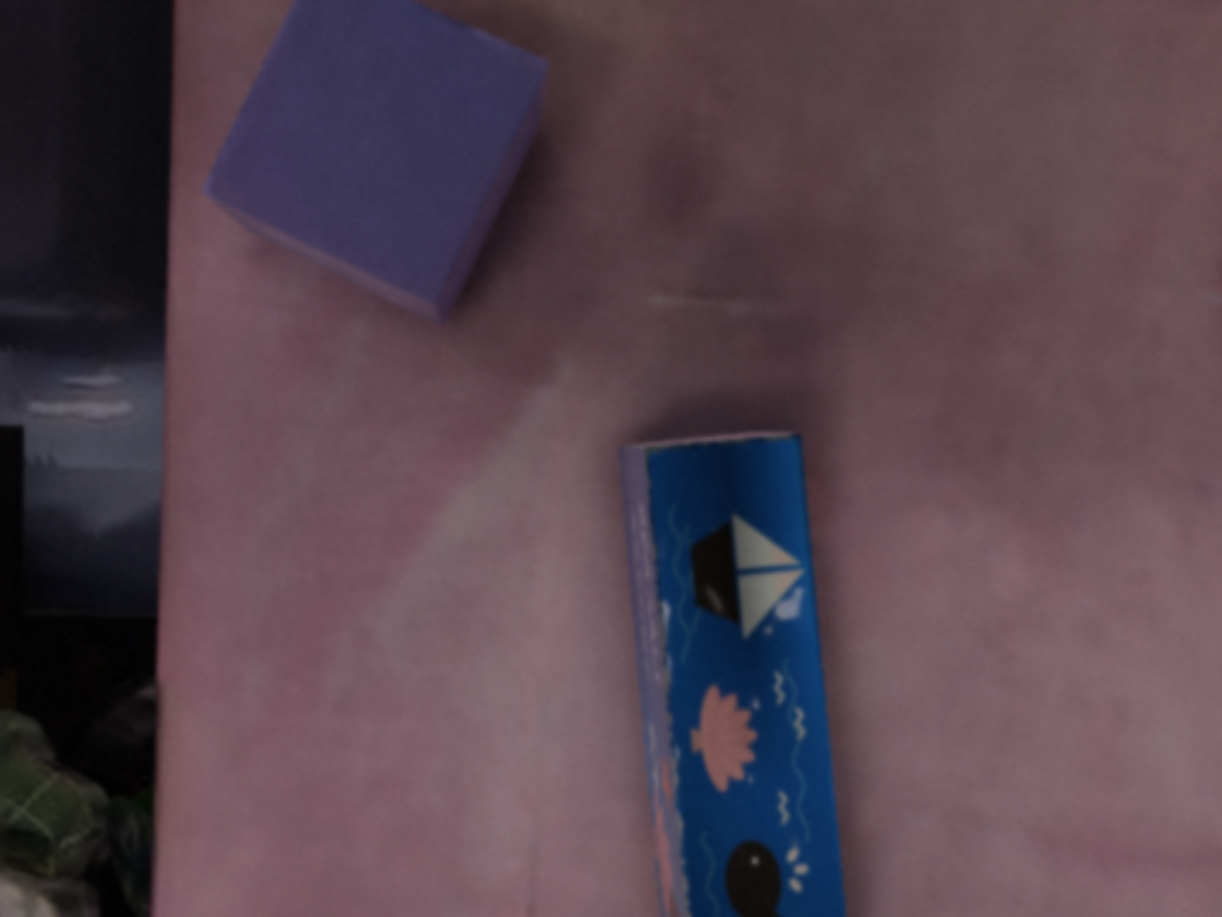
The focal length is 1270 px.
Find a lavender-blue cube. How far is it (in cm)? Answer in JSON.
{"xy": [409, 152], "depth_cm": 33.3}
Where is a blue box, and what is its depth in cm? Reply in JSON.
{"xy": [745, 608], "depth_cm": 35.2}
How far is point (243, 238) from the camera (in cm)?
40.5
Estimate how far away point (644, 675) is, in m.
0.39
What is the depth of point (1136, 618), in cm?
40.4
